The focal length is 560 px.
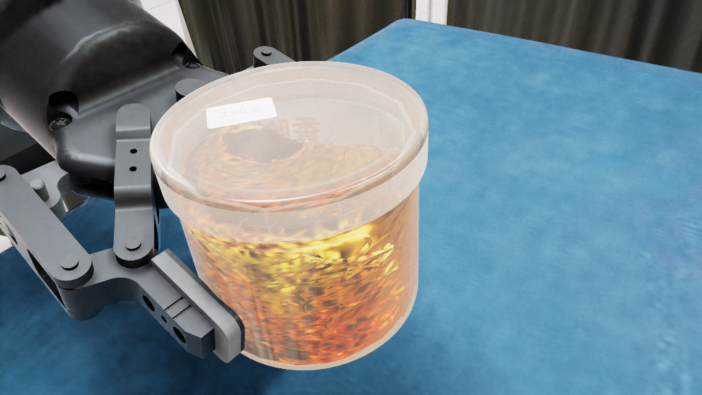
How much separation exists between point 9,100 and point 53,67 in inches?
1.34

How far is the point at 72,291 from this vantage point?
0.174 metres

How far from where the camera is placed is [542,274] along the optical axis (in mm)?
314

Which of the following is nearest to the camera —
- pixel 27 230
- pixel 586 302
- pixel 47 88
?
pixel 27 230

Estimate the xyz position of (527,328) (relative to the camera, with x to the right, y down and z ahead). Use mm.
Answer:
(90, 67, 285)

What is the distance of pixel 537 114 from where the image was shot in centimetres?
45.1

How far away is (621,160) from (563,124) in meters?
0.058

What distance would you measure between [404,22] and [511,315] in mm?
417

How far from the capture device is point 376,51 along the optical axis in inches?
22.30

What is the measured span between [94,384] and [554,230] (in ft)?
0.881

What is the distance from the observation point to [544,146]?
1.362ft

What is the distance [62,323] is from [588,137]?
1.226 feet

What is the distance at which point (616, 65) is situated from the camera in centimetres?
51.3

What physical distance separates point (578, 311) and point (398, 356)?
9.9 centimetres

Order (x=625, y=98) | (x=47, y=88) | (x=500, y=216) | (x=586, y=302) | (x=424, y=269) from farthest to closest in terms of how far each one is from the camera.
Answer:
(x=625, y=98) → (x=500, y=216) → (x=424, y=269) → (x=586, y=302) → (x=47, y=88)

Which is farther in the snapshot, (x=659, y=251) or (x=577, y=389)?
(x=659, y=251)

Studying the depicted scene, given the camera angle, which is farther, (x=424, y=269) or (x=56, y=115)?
(x=424, y=269)

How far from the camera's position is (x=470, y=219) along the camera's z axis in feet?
1.164

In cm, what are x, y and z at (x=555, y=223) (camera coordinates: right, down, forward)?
(12.7, 1.6, 34.8)

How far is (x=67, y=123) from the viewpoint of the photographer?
21.7 cm

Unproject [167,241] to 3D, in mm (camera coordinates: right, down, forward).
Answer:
(-116, 28, 353)

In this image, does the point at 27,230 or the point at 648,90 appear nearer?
the point at 27,230

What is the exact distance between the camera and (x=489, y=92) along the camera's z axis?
48.5 cm
